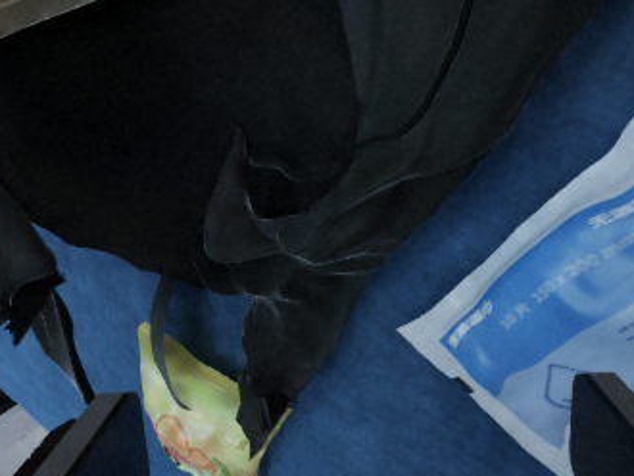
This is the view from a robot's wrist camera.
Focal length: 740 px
- the yellow snack bag at pixel (221, 446) observed depth (centimeters): 38.3
- closer to camera (the point at (569, 20) vs the point at (360, 212)): point at (569, 20)
- lens-to-point at (181, 173) distance (centimeters): 33.0
- nearer to lens (the point at (492, 187) / the point at (269, 325)): point at (492, 187)
- the yellow snack bag at pixel (221, 446) to the point at (181, 173) straight line (centimeters): 14.7
- which nearer the point at (406, 14) vs the point at (531, 133): point at (406, 14)
